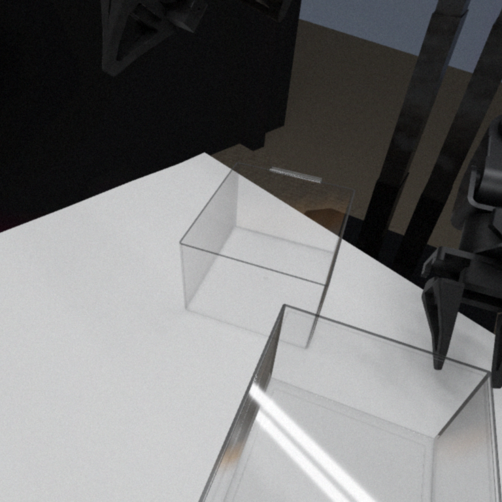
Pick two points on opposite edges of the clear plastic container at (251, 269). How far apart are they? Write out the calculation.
Physical span ≈ 19.4 cm
Endpoints: (236, 326), (280, 168)
Span in the image = √((280 − 236)² + (326 − 168)²) = 164 px
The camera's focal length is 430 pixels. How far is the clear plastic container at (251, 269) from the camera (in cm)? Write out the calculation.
Depth = focal length × physical span / span in the image = 430 × 19.4 / 164 = 50.9 cm
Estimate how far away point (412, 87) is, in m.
0.787
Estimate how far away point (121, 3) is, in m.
0.382
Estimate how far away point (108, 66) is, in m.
0.421
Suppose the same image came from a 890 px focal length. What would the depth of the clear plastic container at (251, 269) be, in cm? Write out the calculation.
Depth = focal length × physical span / span in the image = 890 × 19.4 / 164 = 105.3 cm
